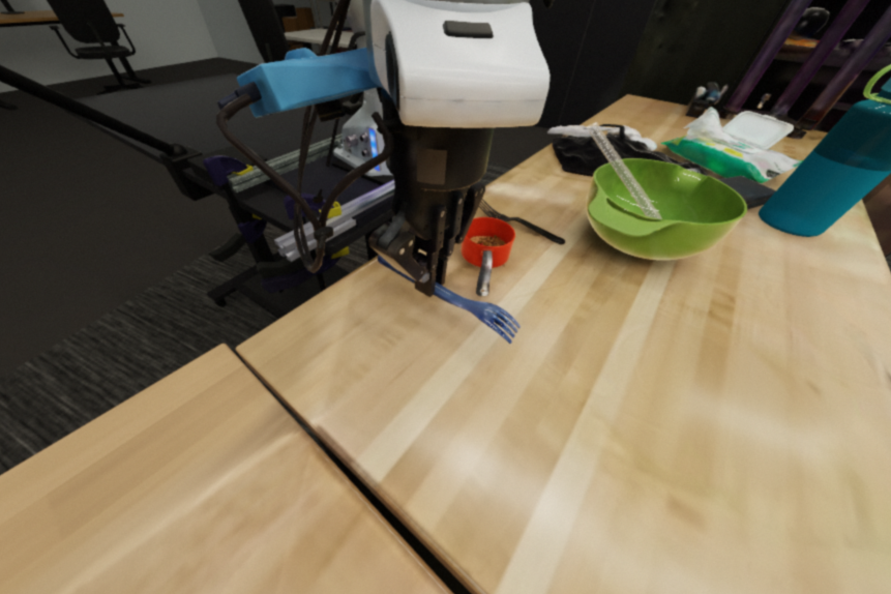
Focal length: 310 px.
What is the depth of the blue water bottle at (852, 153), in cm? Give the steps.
True span: about 9.9 cm
Edges: (831, 129), (878, 183)
Span in the image = sqrt((878 - 831)^2 + (183 - 129)^2) = 72 px
Depth = focal length * true span / span in the image = 310 * 9.9 / 72 = 42.6 cm
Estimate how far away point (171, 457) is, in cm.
24.5
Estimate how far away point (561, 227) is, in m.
0.51
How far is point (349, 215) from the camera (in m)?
0.55
